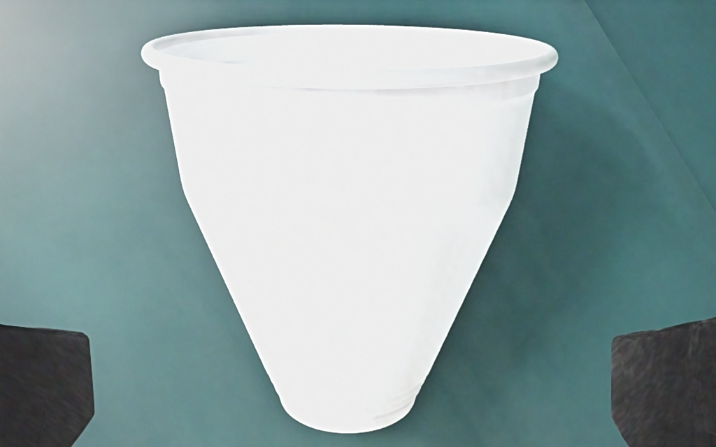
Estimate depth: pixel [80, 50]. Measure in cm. 20.7 cm
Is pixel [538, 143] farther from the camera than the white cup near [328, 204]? Yes
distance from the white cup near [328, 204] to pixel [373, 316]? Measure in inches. 1.0 in
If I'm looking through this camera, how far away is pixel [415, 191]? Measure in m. 0.143 m
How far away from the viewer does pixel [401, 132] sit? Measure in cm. 13.7 cm
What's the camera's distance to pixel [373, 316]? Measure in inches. 6.2 in
